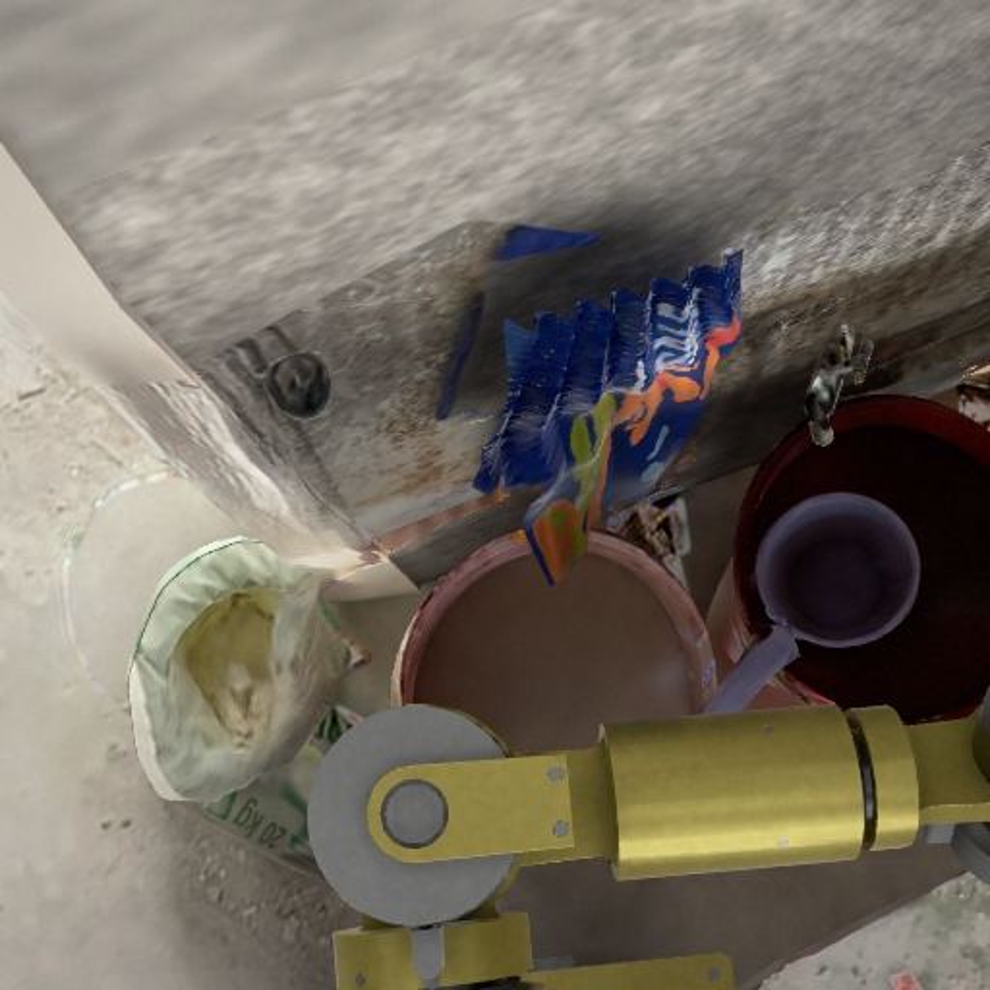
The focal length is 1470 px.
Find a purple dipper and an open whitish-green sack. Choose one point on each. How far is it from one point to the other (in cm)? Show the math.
Purple dipper: at (824, 548), depth ~ 142.0 cm
Open whitish-green sack: at (203, 695), depth ~ 160.5 cm
Difference across the image ~ 65.8 cm
Depth difference = 160.5 - 142.0 = 18.5 cm
Total distance = sqrt(difference across the image**2 + depth difference**2) = sqrt(65.8**2 + 18.5**2) = 68.4 cm
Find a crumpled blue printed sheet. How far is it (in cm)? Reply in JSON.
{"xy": [598, 385], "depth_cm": 95.5}
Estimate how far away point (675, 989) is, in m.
1.456
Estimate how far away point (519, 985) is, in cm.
68.7
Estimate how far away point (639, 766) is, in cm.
74.2
